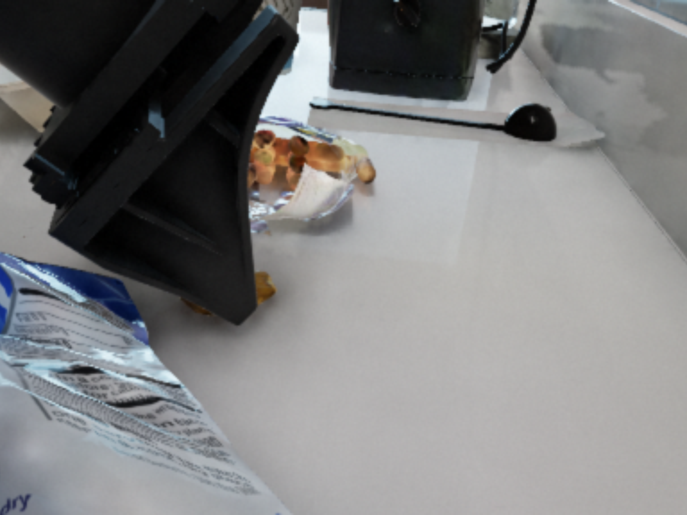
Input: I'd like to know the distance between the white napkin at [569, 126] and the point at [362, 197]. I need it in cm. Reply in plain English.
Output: A straight line from the white napkin at [569, 126] to the point at [362, 197] would be 24.1 cm long.
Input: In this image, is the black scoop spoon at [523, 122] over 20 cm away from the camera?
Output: Yes
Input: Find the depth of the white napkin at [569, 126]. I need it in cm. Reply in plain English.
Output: The depth of the white napkin at [569, 126] is 53.6 cm.
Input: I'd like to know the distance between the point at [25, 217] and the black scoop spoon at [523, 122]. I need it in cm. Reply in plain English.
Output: The straight-line distance between the point at [25, 217] and the black scoop spoon at [523, 122] is 36.8 cm.
